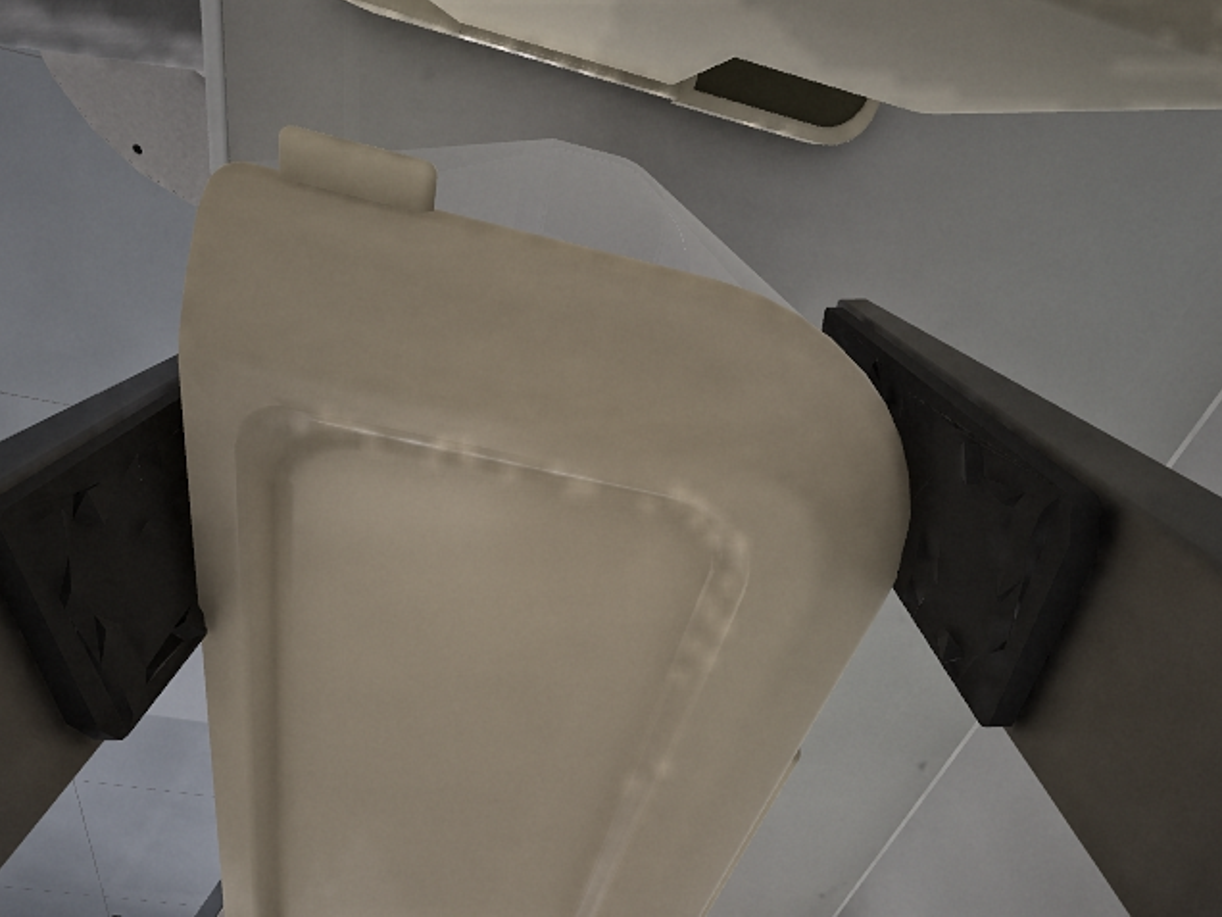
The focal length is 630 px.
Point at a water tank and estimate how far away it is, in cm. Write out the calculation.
Location: (575, 575)
Edge pixels: (192, 520), (908, 520)
Apparent span = 908 - 192 = 716 px
Real span ≈ 6.6 cm
Distance = focal length · real span / apparent span = 630 · 6.6 / 716 = 5.8 cm
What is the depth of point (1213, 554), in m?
0.034
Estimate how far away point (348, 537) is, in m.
0.061
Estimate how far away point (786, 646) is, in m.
0.064
